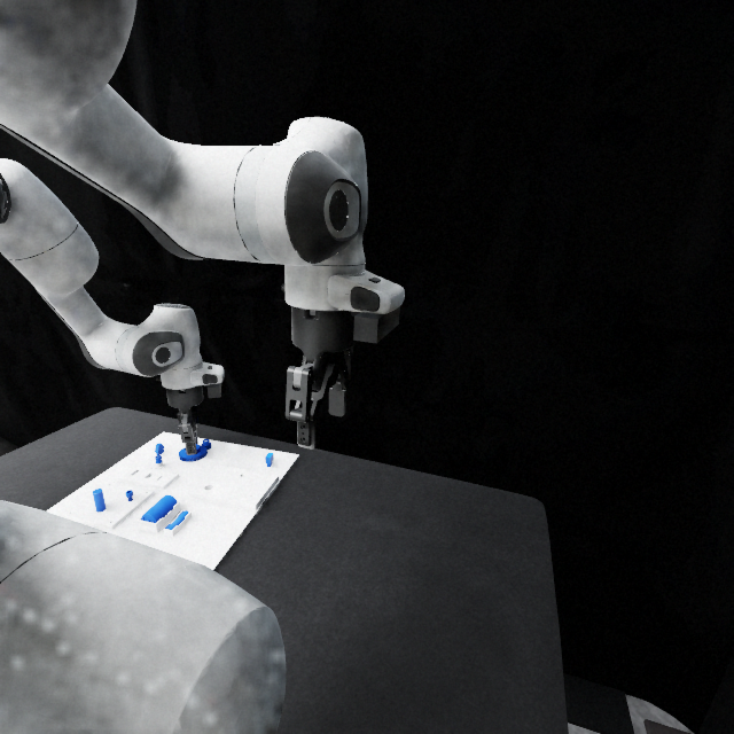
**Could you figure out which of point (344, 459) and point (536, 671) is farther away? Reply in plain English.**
Comparing point (536, 671) and point (344, 459), the more distant object is point (344, 459).

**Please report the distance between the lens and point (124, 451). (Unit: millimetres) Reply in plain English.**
Measured from the camera, point (124, 451) is 1012 mm away.

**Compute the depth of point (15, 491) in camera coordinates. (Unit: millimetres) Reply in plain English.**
In this image, the depth of point (15, 491) is roughly 855 mm.

